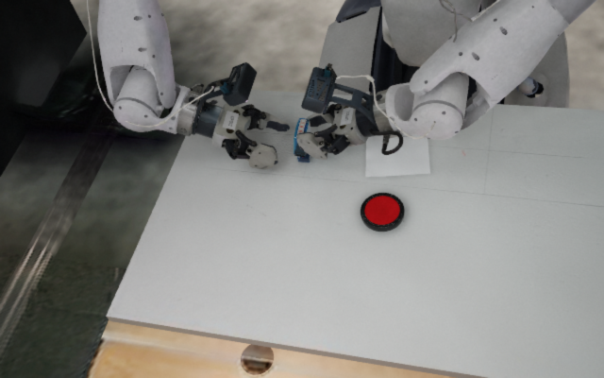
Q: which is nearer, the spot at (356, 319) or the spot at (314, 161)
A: the spot at (356, 319)
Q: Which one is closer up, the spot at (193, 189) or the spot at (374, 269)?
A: the spot at (374, 269)
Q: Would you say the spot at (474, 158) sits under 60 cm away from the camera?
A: no
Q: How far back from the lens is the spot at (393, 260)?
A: 99.6 cm
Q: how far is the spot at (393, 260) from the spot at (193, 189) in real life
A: 37.4 cm
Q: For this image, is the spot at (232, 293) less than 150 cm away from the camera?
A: yes
